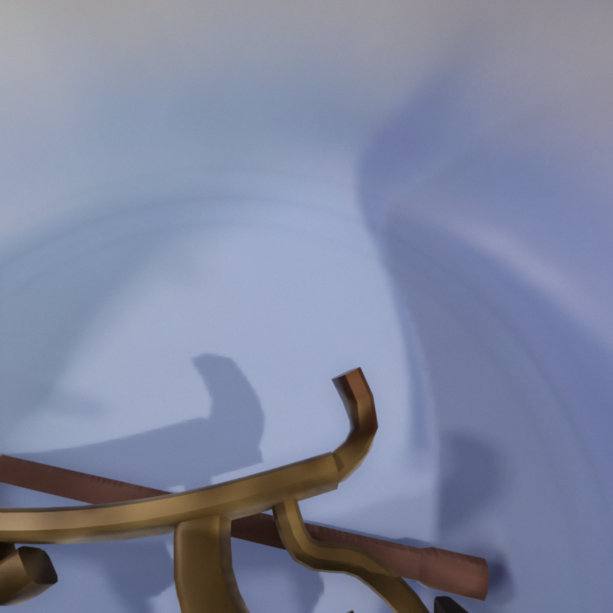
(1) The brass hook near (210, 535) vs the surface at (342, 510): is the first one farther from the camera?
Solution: nope
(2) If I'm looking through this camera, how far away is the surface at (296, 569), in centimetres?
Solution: 12.3 centimetres
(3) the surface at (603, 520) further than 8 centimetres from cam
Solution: yep
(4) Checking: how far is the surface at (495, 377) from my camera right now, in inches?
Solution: 5.8 inches
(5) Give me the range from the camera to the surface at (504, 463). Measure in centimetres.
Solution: 13.5 centimetres
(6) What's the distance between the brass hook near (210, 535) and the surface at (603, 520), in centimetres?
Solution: 10.5 centimetres
